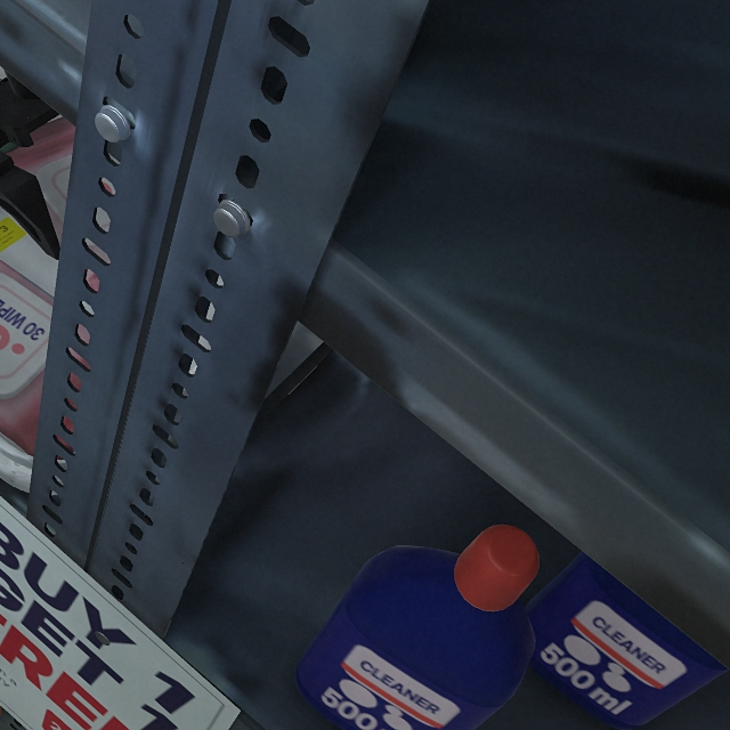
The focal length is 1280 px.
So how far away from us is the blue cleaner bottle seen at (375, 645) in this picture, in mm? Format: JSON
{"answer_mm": 617}
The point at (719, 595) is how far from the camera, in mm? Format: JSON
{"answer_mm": 389}
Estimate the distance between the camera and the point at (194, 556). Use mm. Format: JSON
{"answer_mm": 590}
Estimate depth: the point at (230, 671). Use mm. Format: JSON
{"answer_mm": 712}
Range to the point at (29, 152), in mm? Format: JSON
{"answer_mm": 833}
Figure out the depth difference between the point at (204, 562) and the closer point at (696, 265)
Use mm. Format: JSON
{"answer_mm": 301}
